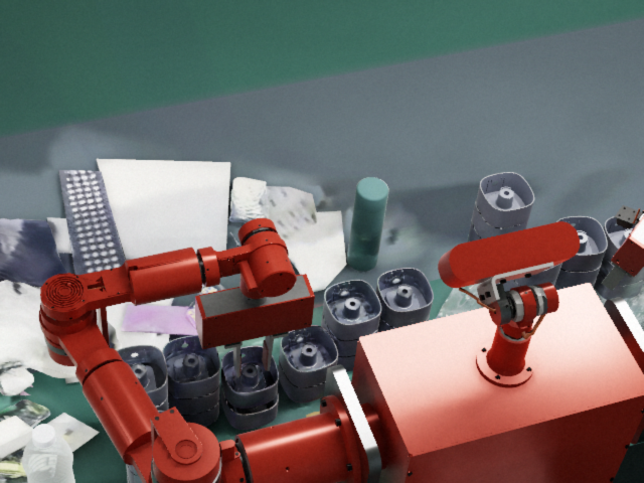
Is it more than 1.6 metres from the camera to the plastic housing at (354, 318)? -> Yep
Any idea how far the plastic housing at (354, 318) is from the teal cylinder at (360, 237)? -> 0.18 metres
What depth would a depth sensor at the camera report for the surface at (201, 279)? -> 1.74 metres
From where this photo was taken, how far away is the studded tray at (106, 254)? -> 2.27 metres
